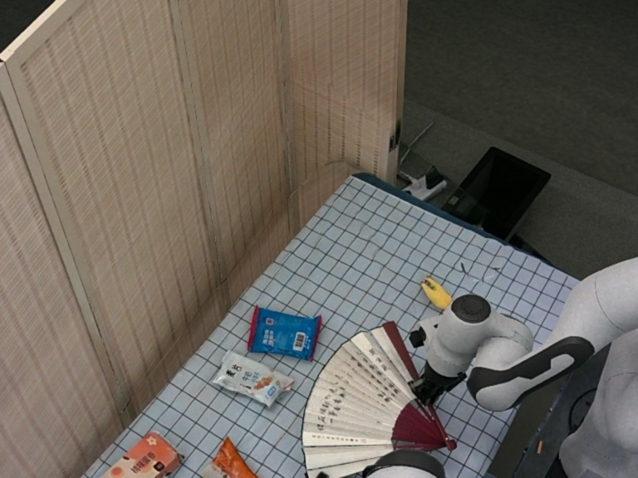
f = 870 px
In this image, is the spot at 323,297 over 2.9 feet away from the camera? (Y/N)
Y
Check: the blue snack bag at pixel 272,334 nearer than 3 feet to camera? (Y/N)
N
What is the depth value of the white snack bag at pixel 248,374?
around 6.6 feet
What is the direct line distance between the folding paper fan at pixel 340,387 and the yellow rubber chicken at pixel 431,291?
around 1.4 feet
